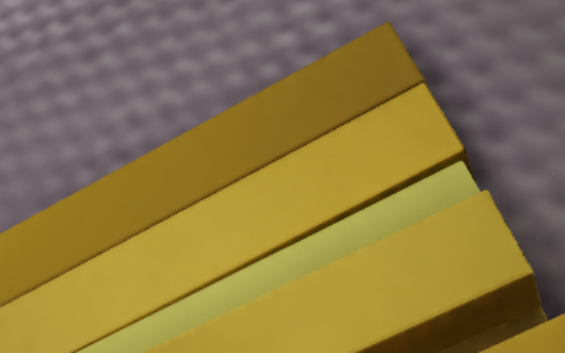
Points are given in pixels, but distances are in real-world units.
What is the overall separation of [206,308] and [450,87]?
0.226ft

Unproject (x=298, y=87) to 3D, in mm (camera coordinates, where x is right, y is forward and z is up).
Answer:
(3, 159, 18)

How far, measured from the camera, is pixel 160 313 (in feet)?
0.485

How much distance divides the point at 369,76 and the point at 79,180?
0.079m

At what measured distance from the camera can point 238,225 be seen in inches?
5.90

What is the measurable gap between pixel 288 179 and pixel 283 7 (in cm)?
5.8

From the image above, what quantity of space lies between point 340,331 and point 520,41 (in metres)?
0.082

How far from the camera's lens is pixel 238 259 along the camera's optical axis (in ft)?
0.482

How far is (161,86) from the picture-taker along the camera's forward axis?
0.194 m

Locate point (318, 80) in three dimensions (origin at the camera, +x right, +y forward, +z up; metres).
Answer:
(0.007, 0.158, 0.020)

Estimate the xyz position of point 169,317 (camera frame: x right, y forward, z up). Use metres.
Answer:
(-0.021, 0.147, -0.027)

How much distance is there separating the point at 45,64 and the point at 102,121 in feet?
0.100

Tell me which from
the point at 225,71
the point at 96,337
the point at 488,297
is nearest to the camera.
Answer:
the point at 488,297

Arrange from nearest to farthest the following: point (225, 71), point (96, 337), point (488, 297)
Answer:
1. point (488, 297)
2. point (96, 337)
3. point (225, 71)

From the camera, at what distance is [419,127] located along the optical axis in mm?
145

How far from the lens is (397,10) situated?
178 mm

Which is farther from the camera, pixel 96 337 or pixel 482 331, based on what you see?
pixel 96 337

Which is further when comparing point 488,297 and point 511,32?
point 511,32

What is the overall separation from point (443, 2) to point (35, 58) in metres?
0.113

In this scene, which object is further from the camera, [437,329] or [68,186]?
[68,186]

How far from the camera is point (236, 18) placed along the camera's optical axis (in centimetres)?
19.5

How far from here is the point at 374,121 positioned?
14.9cm

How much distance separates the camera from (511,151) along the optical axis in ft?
0.503
